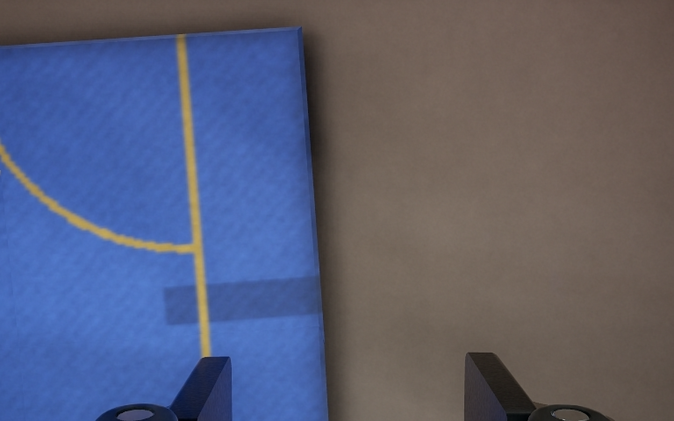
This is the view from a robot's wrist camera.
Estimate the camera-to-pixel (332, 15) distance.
~7.8 in
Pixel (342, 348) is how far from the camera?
~8.1 in
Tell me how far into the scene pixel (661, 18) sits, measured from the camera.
~7.9 in
